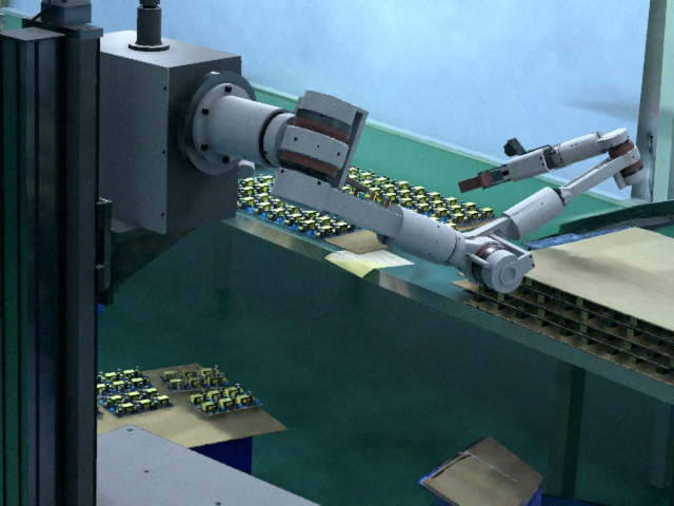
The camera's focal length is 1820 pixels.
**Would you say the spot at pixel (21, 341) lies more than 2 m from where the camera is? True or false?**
True.

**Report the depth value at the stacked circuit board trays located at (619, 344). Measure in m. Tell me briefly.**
Looks like 3.03 m.

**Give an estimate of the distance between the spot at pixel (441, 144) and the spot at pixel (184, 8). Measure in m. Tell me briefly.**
About 1.10 m apart.

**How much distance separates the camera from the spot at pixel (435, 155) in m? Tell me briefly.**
It's 4.30 m away.

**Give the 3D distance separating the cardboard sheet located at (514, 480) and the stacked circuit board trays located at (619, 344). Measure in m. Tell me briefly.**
The distance is about 0.34 m.

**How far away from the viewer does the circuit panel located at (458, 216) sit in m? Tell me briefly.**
The camera is 3.73 m from the circuit panel located at (458, 216).

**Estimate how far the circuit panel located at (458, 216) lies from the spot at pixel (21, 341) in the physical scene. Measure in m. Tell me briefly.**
That's roughly 1.14 m.

